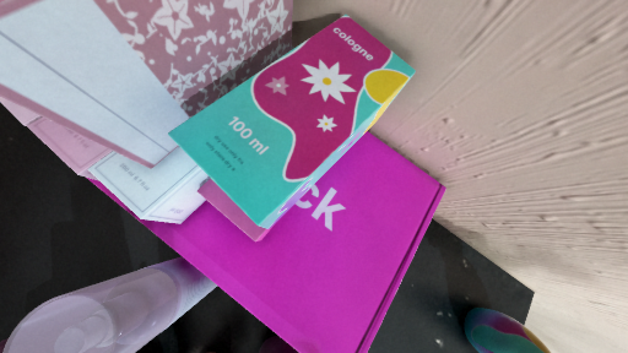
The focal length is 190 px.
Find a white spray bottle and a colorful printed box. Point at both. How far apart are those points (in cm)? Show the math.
White spray bottle: pixel (193, 284), depth ≈ 17.6 cm
Colorful printed box: pixel (319, 79), depth ≈ 11.6 cm
Difference across the image ≈ 19.3 cm
Depth difference = 17.6 - 11.6 = 6.0 cm
Distance = √(difference across the image² + depth difference²) = √(19.3² + 6.0²) = 20.2 cm
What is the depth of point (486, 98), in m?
0.133
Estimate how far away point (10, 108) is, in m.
0.134
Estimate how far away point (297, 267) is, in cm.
17.8
